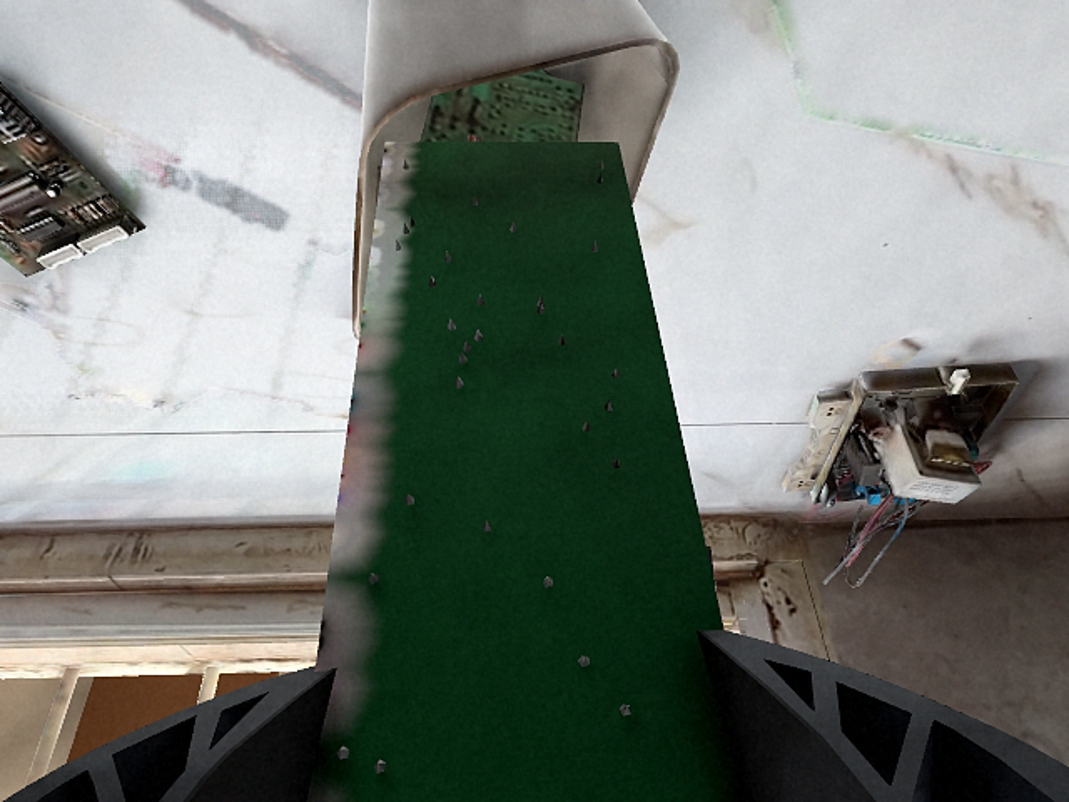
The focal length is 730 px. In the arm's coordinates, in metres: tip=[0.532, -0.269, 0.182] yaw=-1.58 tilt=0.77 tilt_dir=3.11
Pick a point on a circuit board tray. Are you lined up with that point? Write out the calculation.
Circuit board tray: pixel (917, 420)
Spot straight below the gripper: (505, 37)
Offset right in the picture: about 0.219 m
Offset up in the picture: about -0.206 m
Picture right, in the arm's axes = (cos(yaw), sin(yaw)) = (cos(-1.58), sin(-1.58)) = (-0.009, -1.000)
Picture up, in the arm's axes = (-sin(yaw), cos(yaw)) = (1.000, -0.009)
Move = offset right * picture right + offset up * picture up = 0.219 * (-0.009, -1.000) + (-0.206) * (1.000, -0.009) = (-0.208, -0.217) m
Target = tip + move = (0.532, -0.269) + (-0.208, -0.217) = (0.324, -0.486) m
Distance to move = sqrt((-0.208)^2 + (-0.217)^2) = 0.301 m
Lined up (within 0.02 m)? 0.301 >= 0.02, so no
